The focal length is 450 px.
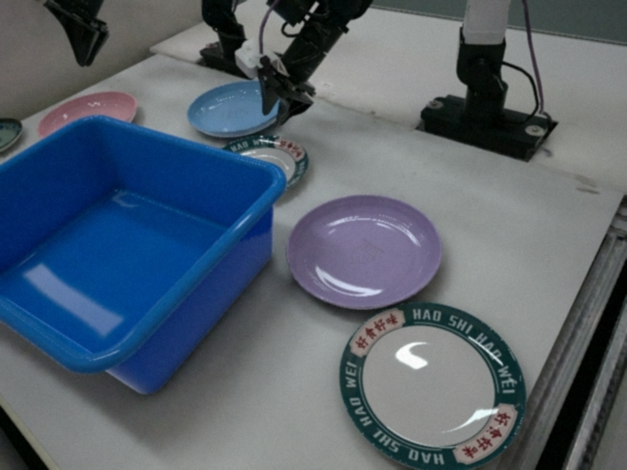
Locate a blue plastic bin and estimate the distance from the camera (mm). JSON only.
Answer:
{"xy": [140, 211], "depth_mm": 704}

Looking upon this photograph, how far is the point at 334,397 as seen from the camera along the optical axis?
463 millimetres

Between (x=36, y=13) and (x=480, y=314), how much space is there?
1.090m

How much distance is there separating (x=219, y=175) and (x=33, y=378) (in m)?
0.325

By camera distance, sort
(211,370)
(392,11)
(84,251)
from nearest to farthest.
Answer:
(211,370) → (84,251) → (392,11)

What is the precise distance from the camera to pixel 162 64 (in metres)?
1.121

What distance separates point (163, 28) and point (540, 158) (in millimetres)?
1028

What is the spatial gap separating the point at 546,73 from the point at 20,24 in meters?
1.104

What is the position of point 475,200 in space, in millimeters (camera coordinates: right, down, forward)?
(237, -51, 652)

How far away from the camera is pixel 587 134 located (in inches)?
28.57

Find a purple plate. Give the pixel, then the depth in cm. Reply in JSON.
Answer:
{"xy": [366, 259], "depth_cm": 58.4}

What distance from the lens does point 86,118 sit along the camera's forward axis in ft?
2.250

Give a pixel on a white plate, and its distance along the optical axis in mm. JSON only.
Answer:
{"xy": [422, 397], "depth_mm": 449}

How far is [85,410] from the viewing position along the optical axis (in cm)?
48.2

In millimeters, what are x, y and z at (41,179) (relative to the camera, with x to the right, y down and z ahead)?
(-398, -82, 652)

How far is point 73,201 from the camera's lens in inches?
27.47

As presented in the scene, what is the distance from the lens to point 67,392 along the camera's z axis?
0.500 metres

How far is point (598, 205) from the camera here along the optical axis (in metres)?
0.619

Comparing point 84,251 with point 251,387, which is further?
point 84,251

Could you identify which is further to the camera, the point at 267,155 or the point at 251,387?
the point at 267,155
